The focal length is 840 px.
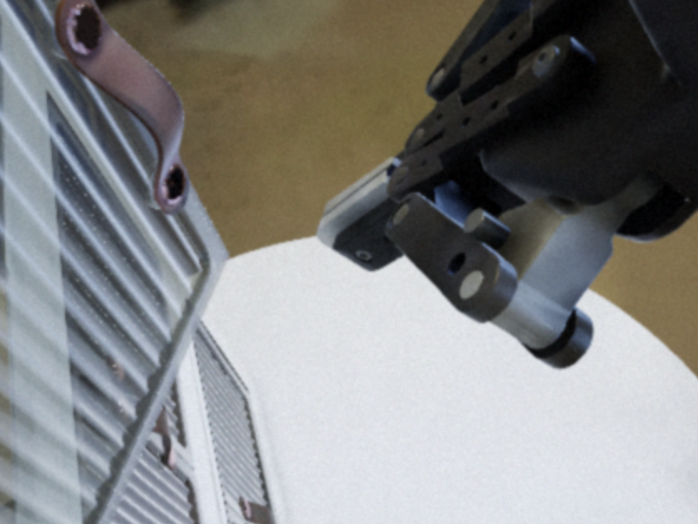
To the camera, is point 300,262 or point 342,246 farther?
point 300,262

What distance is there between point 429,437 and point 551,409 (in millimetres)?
137

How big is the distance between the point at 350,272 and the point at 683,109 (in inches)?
36.79

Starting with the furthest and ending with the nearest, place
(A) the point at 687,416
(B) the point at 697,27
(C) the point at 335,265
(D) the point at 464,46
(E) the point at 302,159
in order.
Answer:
(E) the point at 302,159, (C) the point at 335,265, (A) the point at 687,416, (D) the point at 464,46, (B) the point at 697,27

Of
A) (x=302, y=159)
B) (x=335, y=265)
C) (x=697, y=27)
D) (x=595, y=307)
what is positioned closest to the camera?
(x=697, y=27)

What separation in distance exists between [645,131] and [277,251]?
97.7 centimetres

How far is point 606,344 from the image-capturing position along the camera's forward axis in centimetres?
94.1

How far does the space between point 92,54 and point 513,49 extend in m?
0.14

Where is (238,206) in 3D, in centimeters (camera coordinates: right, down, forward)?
(-27.7, -13.9, 211.8)

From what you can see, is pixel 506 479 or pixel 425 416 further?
pixel 425 416

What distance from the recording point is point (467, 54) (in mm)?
211

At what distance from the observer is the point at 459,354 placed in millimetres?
970

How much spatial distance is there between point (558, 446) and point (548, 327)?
0.78m

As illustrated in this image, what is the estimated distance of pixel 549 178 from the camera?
0.490 feet

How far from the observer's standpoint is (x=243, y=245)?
6.716 ft

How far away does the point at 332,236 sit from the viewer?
239mm

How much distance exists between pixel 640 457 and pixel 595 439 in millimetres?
48

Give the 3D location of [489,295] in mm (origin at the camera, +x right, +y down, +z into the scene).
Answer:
(24, 6, 144)

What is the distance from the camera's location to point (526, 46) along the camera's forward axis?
179 mm

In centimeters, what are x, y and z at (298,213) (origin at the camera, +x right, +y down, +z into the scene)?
(-12.3, -11.9, 206.9)

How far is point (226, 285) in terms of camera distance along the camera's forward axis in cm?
108.6

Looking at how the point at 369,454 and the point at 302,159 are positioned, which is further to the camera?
the point at 302,159

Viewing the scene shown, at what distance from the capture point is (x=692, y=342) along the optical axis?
168.7 centimetres
